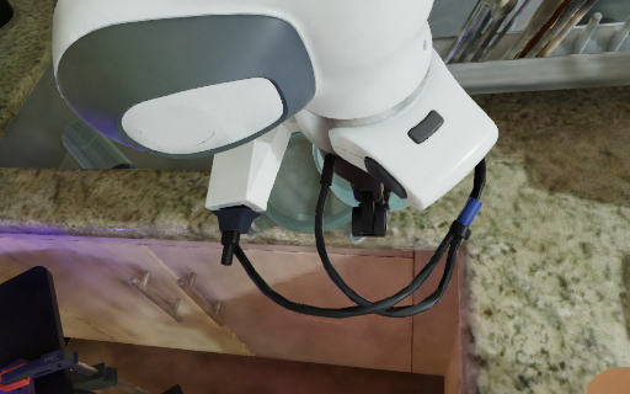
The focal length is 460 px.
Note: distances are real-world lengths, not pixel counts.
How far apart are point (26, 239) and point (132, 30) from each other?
0.724 metres

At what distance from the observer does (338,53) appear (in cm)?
19.9

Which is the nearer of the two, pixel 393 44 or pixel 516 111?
pixel 393 44

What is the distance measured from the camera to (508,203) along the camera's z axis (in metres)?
0.521

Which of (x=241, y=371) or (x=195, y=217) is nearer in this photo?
(x=195, y=217)

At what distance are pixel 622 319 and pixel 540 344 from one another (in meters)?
0.080

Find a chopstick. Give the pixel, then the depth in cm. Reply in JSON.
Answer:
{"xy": [545, 51], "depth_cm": 51.4}

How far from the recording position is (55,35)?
18.4cm

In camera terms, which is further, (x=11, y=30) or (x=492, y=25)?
(x=11, y=30)

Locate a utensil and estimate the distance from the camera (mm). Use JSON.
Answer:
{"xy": [535, 20], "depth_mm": 493}

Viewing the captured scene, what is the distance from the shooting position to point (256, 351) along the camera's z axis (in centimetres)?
117.9

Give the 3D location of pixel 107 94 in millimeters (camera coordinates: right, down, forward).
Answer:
(-81, -40, 181)

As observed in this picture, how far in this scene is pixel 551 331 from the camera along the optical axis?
0.438 m

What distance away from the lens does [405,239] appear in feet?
1.720

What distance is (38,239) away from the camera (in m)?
0.750

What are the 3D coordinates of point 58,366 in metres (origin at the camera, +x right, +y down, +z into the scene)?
(-0.331, 0.218, 0.597)

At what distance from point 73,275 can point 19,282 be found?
156 mm

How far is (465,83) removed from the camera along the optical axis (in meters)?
0.552

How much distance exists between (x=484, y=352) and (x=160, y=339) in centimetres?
98.3
